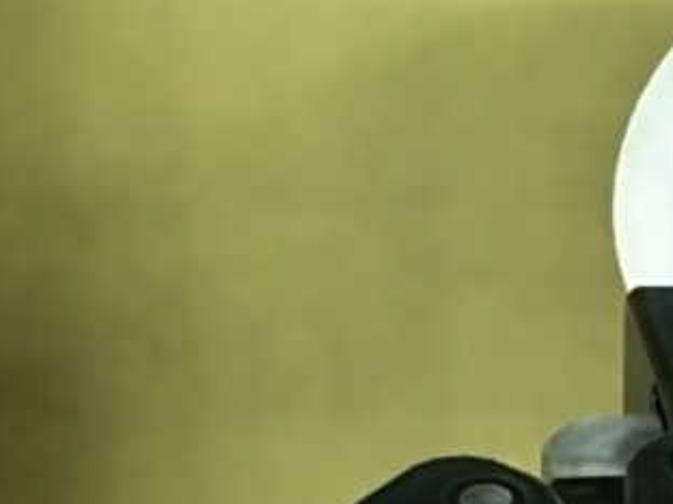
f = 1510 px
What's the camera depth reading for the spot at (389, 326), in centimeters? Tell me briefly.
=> The spot at (389, 326) sits about 27.9cm away.
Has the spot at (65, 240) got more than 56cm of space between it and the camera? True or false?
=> false
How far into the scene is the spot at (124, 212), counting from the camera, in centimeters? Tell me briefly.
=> It's roughly 27.2cm from the lens.
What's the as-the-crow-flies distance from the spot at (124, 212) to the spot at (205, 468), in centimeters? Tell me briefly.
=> Looks like 5.4cm.
